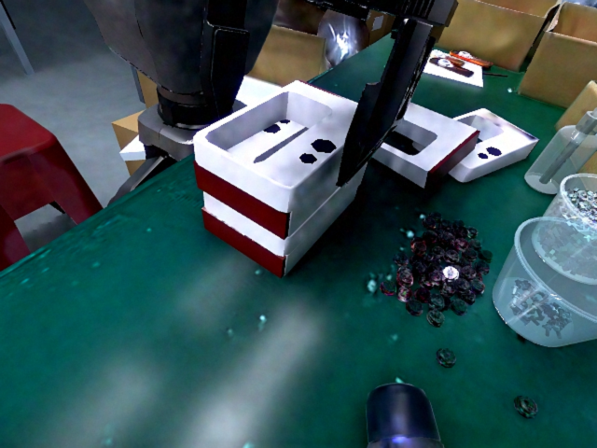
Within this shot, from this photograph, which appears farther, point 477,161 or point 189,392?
point 477,161

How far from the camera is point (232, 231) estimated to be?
0.202 meters

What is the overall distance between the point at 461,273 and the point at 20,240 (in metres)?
1.033

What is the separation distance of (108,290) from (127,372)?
5.1 centimetres

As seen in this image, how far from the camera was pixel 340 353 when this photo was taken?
17.4 centimetres

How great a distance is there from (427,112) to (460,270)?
0.512 feet

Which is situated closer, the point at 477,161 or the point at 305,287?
the point at 305,287

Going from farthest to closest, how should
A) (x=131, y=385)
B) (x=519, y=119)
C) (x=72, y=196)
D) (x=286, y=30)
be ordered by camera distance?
(x=286, y=30), (x=72, y=196), (x=519, y=119), (x=131, y=385)

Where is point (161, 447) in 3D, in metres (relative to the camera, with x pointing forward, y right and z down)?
(0.139, -0.058, 0.095)

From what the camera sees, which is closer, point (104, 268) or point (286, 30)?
point (104, 268)

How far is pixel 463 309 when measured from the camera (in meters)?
0.195

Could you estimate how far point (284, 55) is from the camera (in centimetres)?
106.2

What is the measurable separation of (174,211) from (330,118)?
0.412 feet

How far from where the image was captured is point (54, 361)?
158 mm

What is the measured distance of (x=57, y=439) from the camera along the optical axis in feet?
0.451

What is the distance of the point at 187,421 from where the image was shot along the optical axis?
0.146 m

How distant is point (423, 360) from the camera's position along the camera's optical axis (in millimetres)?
176

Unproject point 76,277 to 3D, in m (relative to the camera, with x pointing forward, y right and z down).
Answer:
(0.189, -0.129, 0.031)

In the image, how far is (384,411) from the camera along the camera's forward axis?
0.133m

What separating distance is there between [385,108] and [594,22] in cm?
60.5

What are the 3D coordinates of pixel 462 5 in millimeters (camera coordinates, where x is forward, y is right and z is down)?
(483, 242, -324)

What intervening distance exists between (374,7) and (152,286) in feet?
0.593

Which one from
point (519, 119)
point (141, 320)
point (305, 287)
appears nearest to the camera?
point (141, 320)
